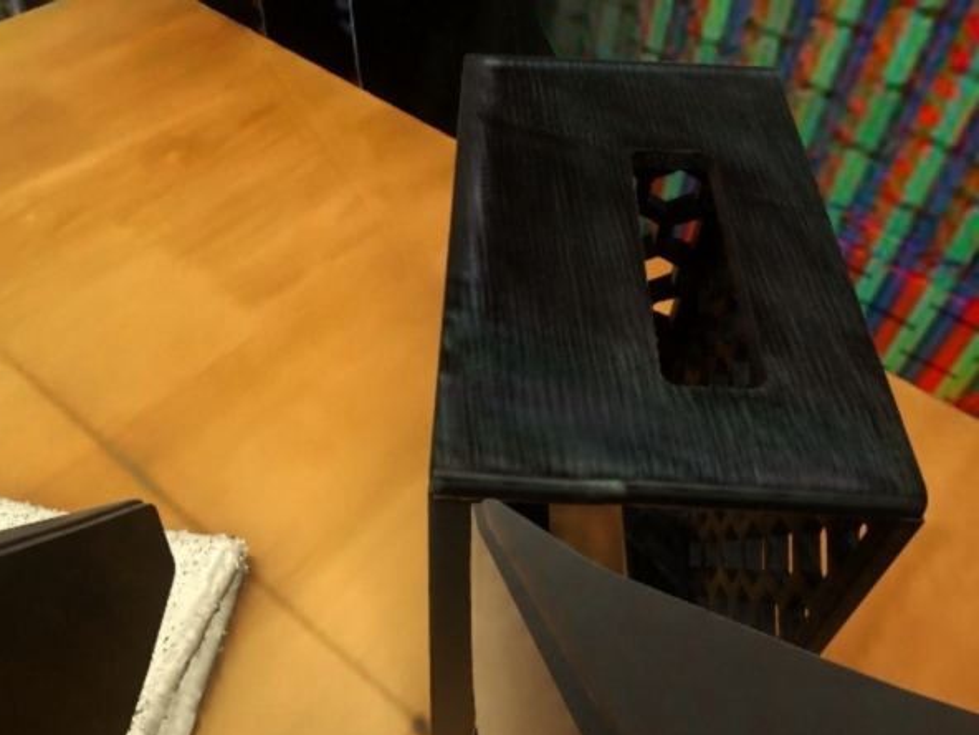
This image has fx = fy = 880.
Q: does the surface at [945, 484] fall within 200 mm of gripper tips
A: no
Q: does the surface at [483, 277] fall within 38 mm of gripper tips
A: no
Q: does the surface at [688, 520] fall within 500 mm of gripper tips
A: yes
